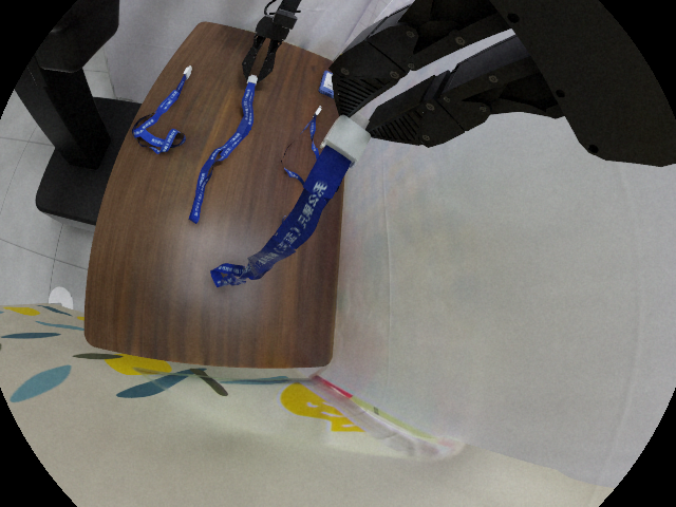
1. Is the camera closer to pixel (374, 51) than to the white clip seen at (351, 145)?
Yes.
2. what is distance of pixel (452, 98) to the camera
The estimated depth of pixel (452, 98) from the camera is 8.4 cm.
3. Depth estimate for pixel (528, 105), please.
From the lens, pixel (528, 105) is about 6.4 cm away.
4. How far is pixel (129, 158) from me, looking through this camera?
The estimated depth of pixel (129, 158) from the camera is 39.9 cm.
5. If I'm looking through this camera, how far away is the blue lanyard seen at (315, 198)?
The range from the camera to the blue lanyard seen at (315, 198) is 14.4 cm.
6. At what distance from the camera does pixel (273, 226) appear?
The camera is separated from pixel (273, 226) by 56.1 cm.
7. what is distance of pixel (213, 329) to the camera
The depth of pixel (213, 329) is 46.3 cm.
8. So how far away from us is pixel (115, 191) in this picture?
The distance from the camera to pixel (115, 191) comes out to 38.0 cm.
